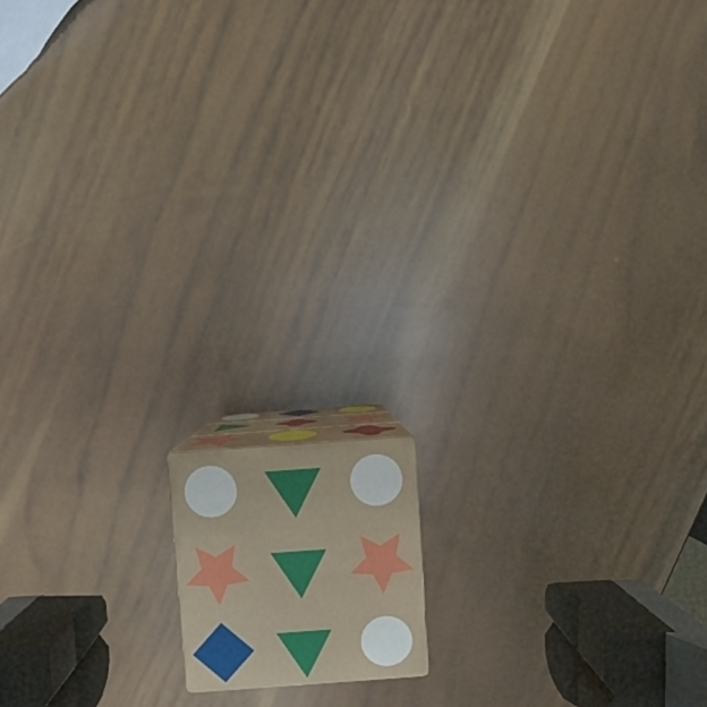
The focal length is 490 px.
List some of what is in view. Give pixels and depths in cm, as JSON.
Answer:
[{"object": "cube", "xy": [261, 565], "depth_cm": 10.8}]

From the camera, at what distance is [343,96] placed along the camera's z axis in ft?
0.53

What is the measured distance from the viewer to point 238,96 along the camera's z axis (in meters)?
0.16

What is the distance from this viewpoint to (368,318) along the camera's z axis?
0.541 feet

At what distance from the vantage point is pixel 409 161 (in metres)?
0.17

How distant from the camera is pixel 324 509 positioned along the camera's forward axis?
0.357ft

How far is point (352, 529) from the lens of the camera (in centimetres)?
10.9

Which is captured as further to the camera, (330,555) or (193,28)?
(193,28)

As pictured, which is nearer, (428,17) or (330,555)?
(330,555)

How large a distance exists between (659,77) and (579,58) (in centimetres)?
2.7

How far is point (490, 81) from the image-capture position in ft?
0.55

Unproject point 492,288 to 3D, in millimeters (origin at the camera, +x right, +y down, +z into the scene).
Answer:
(46, -22, 168)

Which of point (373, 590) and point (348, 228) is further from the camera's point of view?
point (348, 228)

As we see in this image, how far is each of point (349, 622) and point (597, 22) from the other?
196 millimetres

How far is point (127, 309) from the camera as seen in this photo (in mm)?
159

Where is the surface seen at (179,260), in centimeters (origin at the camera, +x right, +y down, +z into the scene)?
(-5.8, -3.1, 16.0)

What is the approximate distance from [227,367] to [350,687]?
0.12 meters

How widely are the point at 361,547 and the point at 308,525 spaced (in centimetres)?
1.3
